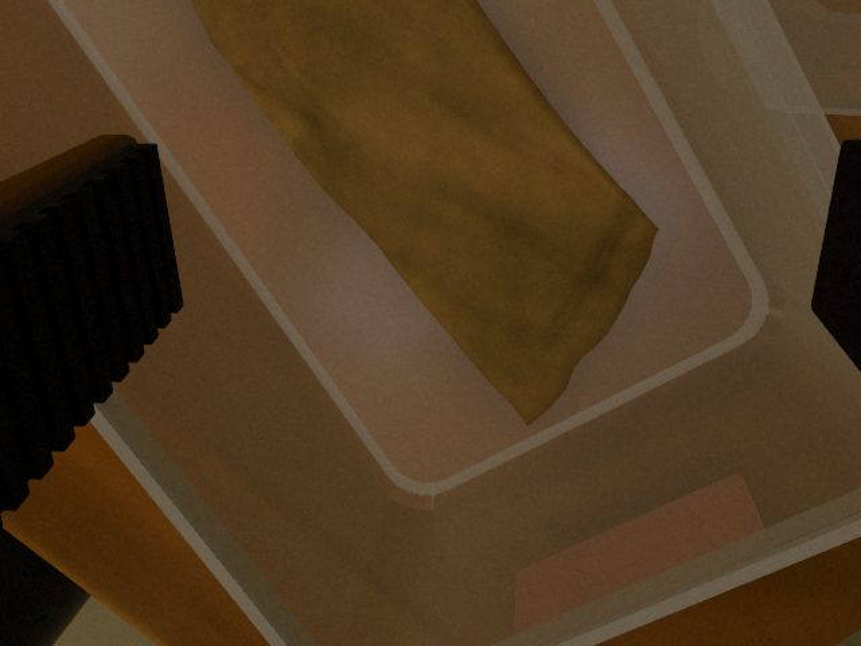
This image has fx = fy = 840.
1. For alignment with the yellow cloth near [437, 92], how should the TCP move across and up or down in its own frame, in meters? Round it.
left 0.01 m, up 0.01 m
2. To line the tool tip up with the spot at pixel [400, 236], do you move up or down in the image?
down
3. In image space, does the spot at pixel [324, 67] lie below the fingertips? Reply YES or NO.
NO
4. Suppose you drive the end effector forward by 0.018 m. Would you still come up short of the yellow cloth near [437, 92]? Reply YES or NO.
YES
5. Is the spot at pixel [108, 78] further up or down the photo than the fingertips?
up
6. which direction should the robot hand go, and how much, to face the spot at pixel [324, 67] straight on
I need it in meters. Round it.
left 0.03 m, up 0.01 m
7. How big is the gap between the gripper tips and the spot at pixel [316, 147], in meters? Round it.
0.05 m
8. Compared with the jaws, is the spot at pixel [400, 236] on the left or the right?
left
